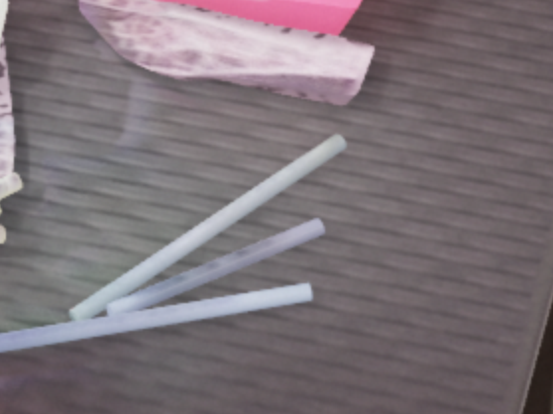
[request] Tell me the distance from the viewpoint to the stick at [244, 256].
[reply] That's 1.79 m.
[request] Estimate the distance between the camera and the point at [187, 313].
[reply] The point at [187, 313] sits about 1.77 m away.
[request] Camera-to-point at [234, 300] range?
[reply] About 1.77 m from the camera.
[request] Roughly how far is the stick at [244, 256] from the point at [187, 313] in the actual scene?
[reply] About 0.04 m, straight-line.
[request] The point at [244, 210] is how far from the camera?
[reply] The depth is 1.81 m.
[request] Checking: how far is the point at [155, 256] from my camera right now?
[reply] 1.79 m.
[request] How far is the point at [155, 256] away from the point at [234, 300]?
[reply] About 0.04 m, straight-line.
